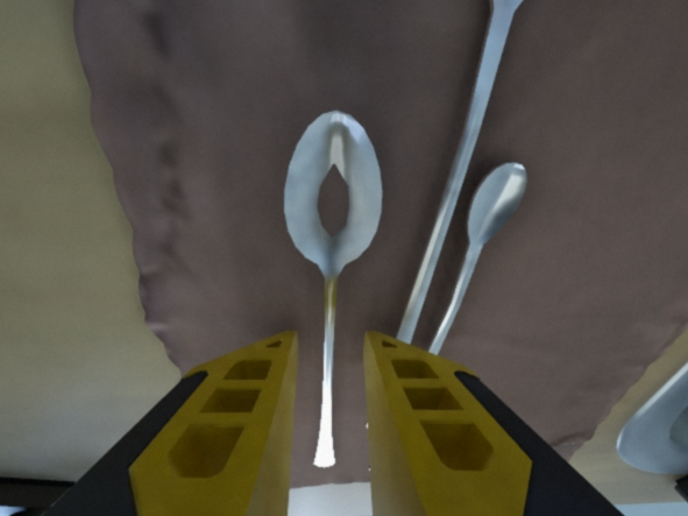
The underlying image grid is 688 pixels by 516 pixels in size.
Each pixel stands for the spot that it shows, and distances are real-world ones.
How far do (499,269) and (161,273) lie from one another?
0.391 ft

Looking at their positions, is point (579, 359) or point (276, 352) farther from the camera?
point (579, 359)

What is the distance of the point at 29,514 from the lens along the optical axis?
5.23 inches

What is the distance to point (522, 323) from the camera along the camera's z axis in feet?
0.337

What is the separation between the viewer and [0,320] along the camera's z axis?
86 millimetres

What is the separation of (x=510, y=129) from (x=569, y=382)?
5.19 inches

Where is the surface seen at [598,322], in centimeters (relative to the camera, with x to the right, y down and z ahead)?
(10.6, 2.7, 10.5)

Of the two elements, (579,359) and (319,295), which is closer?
(319,295)

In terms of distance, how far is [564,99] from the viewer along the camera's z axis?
65 mm

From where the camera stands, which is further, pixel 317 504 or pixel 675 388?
pixel 317 504

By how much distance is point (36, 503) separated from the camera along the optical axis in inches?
5.35

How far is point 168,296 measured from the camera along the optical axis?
3.30 inches

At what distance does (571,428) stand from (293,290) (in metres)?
0.185

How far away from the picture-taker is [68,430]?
12.2 centimetres

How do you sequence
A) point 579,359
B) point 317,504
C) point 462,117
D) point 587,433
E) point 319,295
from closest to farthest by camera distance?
point 462,117 → point 319,295 → point 579,359 → point 587,433 → point 317,504

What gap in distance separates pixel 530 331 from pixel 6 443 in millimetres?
282

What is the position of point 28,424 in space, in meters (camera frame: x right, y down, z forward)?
(-0.169, 0.089, 0.117)

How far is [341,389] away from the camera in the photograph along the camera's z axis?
11.7 cm

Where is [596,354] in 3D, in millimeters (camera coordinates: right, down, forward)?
(115, 45, 115)

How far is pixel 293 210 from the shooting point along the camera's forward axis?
2.75 inches

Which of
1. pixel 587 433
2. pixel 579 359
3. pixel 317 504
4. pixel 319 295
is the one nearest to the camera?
pixel 319 295

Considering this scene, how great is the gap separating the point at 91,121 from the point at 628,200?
6.13 inches

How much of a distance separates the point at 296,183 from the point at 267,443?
0.194ft
